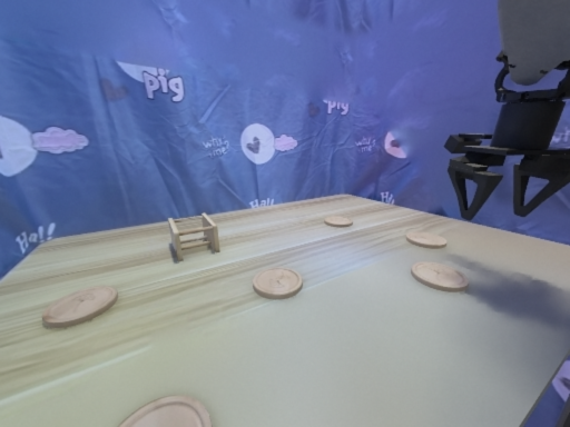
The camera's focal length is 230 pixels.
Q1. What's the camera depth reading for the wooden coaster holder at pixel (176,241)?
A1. About 43.3 cm

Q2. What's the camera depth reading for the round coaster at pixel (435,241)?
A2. About 50.1 cm

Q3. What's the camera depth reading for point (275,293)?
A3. About 33.2 cm

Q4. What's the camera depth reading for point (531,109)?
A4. About 27.4 cm

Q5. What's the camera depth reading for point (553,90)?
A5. About 25.6 cm

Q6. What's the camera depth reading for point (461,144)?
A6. About 37.9 cm

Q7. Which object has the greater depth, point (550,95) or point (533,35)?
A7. Point (550,95)

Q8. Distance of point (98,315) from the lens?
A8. About 30.3 cm

